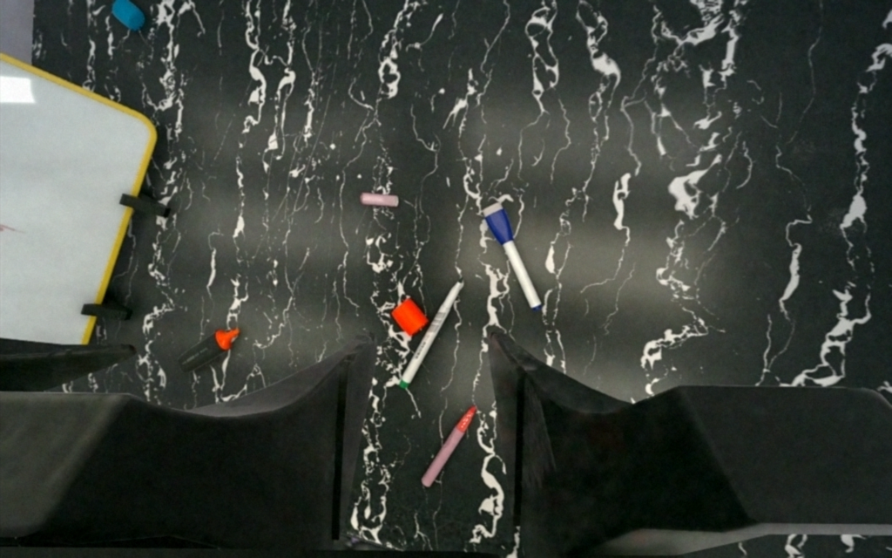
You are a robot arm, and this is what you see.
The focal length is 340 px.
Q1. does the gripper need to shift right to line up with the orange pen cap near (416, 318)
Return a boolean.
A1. False

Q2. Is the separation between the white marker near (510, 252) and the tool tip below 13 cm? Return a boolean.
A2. False

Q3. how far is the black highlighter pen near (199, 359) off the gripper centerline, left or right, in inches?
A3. 11.8 to the left

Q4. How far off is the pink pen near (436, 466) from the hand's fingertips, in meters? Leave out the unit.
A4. 0.282

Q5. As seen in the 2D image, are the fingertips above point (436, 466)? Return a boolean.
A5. True

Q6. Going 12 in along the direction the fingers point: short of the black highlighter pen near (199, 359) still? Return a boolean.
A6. False

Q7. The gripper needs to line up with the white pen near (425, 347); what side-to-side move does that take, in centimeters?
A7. 1.8 to the left

